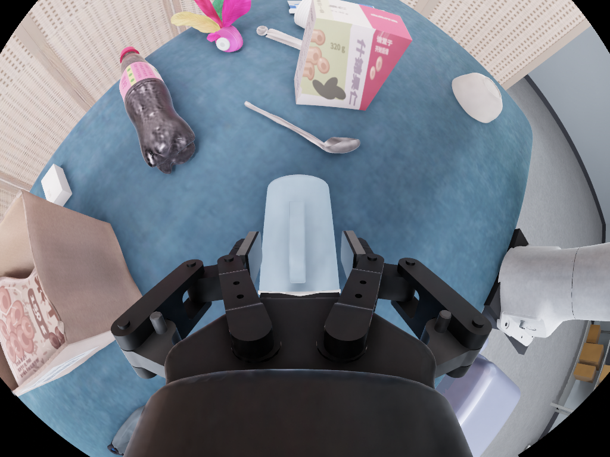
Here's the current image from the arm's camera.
Distance of the cola bottle located at (x=158, y=118) from the lens, in inches?
around 8.4 inches

How far is the spot at pixel (x=393, y=373) from me, looking through this camera, in inches?
around 2.1 inches

Need depth of the silver spoon located at (x=338, y=144) from the camera. [inches]
around 10.8 inches

Camera-wise, the spot at pixel (x=462, y=30) or the silver utensil located at (x=279, y=38), which is closer?
the silver utensil located at (x=279, y=38)

Which of these two is further from the camera: the pale blue cup located at (x=302, y=266), the small white box located at (x=53, y=187)?
the small white box

Estimate depth: the colourful feathered toy located at (x=224, y=41). [inches]
around 11.0 inches

Which is closer to the camera if you compare the white bowl located at (x=486, y=107) and the spot at pixel (x=204, y=345)?
the spot at pixel (x=204, y=345)

